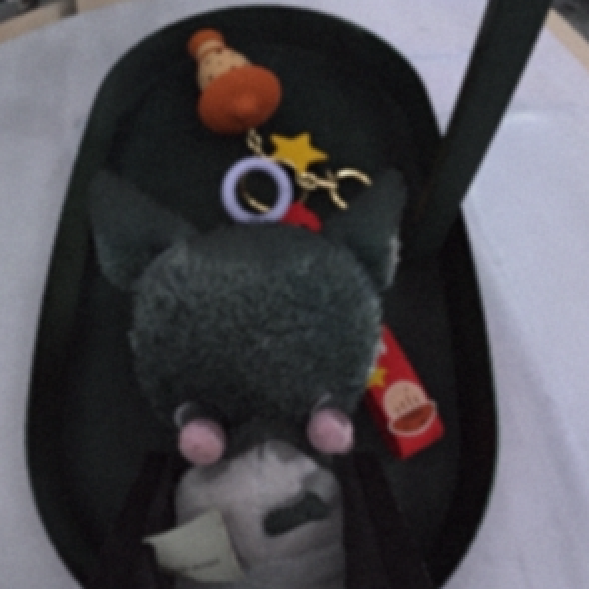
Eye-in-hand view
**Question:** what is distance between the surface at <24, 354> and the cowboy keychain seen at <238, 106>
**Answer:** In the real scene, the surface at <24, 354> and the cowboy keychain seen at <238, 106> are separated by 0.138 m, point to point.

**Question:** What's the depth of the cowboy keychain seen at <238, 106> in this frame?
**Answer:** Seen from the camera, the cowboy keychain seen at <238, 106> lies at a depth of 0.189 m.

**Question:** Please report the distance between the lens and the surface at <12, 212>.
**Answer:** The distance from the camera to the surface at <12, 212> is 0.191 m.

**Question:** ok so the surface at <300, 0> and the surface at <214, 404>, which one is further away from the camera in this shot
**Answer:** When the surface at <300, 0> and the surface at <214, 404> are compared by camera distance, the farther is the surface at <300, 0>.

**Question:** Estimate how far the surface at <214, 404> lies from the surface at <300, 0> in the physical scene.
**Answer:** The distance separating the surface at <300, 0> and the surface at <214, 404> is roughly 0.291 m.

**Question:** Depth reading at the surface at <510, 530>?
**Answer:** Looking through the camera, the surface at <510, 530> is about 0.146 m away.

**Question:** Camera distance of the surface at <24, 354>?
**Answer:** Measured from the camera, the surface at <24, 354> is 0.162 m away.

